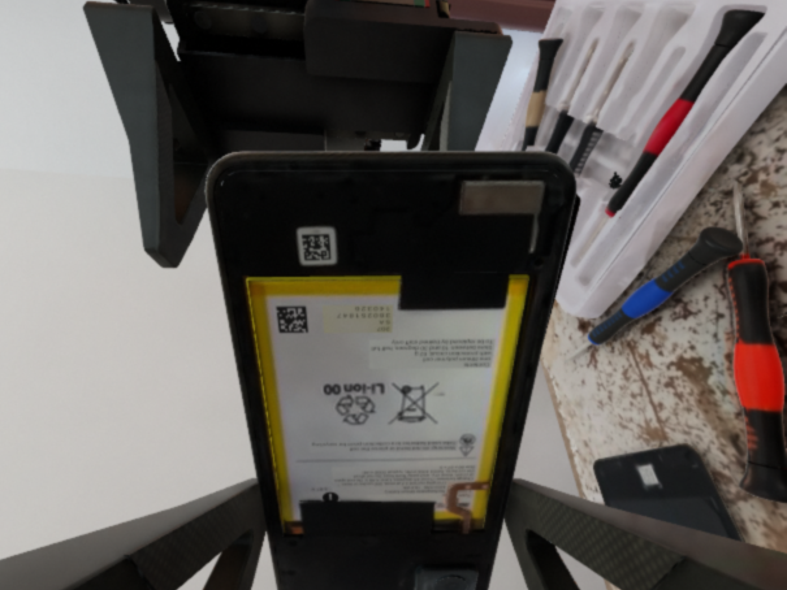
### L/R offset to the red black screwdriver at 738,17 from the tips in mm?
right 143 mm

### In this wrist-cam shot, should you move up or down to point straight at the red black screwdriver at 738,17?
up

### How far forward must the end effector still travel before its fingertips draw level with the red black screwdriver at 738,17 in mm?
43 mm

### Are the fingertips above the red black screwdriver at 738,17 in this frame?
no

